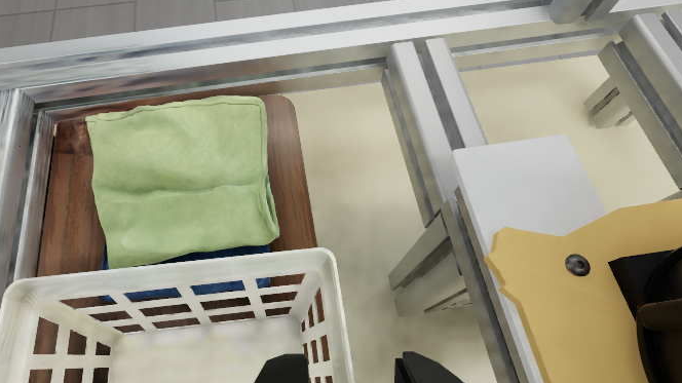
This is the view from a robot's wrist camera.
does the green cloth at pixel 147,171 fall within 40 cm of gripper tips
Yes
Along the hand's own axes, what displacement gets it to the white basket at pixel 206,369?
Left: 6.7 cm; down: 5.4 cm; forward: 8.0 cm
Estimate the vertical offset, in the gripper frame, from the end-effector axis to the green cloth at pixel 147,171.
Up: 4.8 cm
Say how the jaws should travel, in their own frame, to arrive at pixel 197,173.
Left: 8.0 cm; up: 4.7 cm; forward: 12.8 cm
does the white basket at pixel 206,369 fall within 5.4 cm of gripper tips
No
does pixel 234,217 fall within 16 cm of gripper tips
Yes
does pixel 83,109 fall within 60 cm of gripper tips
Yes
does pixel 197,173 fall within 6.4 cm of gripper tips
No
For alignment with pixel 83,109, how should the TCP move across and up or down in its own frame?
Left: 16.9 cm; up: 8.6 cm
